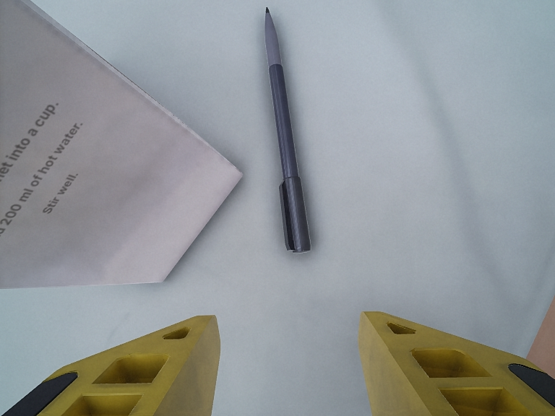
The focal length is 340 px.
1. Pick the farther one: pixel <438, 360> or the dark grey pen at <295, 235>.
The dark grey pen at <295, 235>
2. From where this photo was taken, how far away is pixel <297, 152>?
Approx. 18.9 cm
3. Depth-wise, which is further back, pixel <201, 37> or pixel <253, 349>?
Pixel <201, 37>
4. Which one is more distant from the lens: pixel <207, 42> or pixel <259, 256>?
Pixel <207, 42>
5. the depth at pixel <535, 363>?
Approx. 15.0 cm
